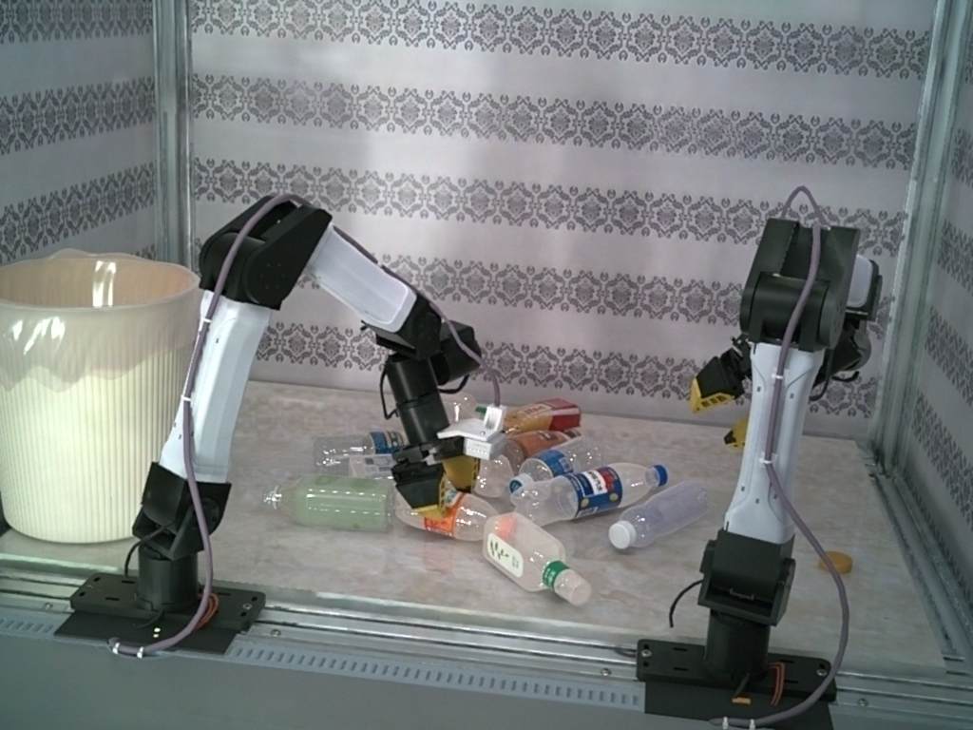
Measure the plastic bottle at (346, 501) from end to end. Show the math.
Real span ~ 15.4 cm
Edge pixels: (272, 497), (394, 505)
Span in pixels = sqrt((394 - 272)**2 + (505 - 497)**2) = 122 px
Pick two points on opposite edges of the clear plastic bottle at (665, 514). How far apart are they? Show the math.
Real span ~ 5.3 cm
Edge pixels: (655, 494), (674, 531)
Span in pixels = sqrt((674 - 655)**2 + (531 - 494)**2) = 42 px
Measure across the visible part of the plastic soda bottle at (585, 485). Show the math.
Real span ~ 5.9 cm
Edge pixels: (582, 470), (591, 514)
Span in pixels = sqrt((591 - 582)**2 + (514 - 470)**2) = 45 px
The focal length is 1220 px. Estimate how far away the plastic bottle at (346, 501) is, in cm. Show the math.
Distance from the camera = focal length * real span / span in pixels = 1220 * 15.4 / 122 = 154.0 cm
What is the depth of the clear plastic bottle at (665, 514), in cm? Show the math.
Distance from the camera = focal length * real span / span in pixels = 1220 * 5.3 / 42 = 154.0 cm
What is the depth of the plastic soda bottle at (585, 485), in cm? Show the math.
Distance from the camera = focal length * real span / span in pixels = 1220 * 5.9 / 45 = 160.0 cm
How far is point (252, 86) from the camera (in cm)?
194.8
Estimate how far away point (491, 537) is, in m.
1.45
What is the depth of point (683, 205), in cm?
191.4
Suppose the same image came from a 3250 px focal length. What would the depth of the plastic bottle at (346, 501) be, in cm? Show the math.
Distance from the camera = focal length * real span / span in pixels = 3250 * 15.4 / 122 = 410.2 cm
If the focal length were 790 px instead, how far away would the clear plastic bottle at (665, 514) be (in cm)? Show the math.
Distance from the camera = focal length * real span / span in pixels = 790 * 5.3 / 42 = 99.7 cm
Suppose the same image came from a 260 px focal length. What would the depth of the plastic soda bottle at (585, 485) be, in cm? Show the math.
Distance from the camera = focal length * real span / span in pixels = 260 * 5.9 / 45 = 34.1 cm
